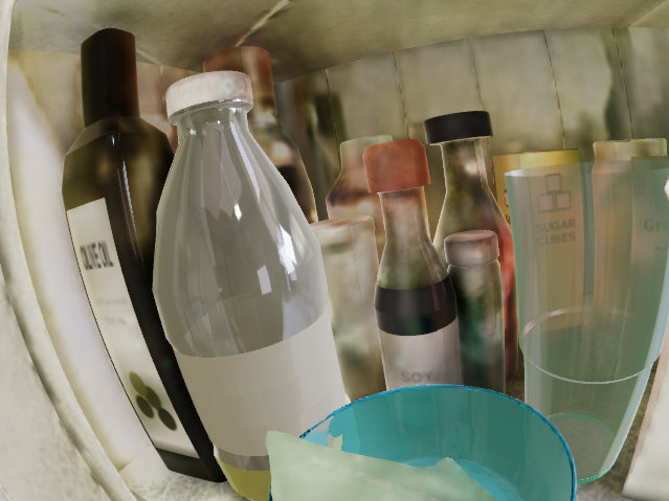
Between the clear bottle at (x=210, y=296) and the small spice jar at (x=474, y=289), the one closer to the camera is the clear bottle.
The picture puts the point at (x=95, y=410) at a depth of 7.1 inches.
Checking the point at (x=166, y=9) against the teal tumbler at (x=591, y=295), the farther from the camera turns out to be the point at (x=166, y=9).
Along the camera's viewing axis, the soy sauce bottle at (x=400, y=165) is 6.3 inches out.
